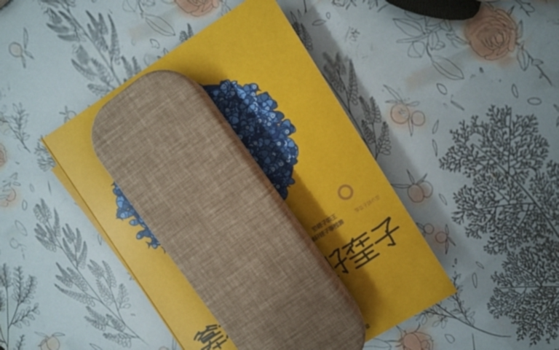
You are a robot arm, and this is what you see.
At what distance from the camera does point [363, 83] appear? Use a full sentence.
Point [363, 83] appears at a camera distance of 21.5 cm.
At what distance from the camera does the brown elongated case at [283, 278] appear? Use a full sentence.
The brown elongated case at [283, 278] appears at a camera distance of 17.4 cm.
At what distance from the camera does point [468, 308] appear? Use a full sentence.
Point [468, 308] appears at a camera distance of 22.3 cm.
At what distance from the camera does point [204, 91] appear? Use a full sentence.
Point [204, 91] appears at a camera distance of 18.1 cm.
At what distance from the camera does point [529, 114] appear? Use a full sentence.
Point [529, 114] appears at a camera distance of 21.2 cm.
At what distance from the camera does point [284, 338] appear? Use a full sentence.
Point [284, 338] appears at a camera distance of 17.6 cm.
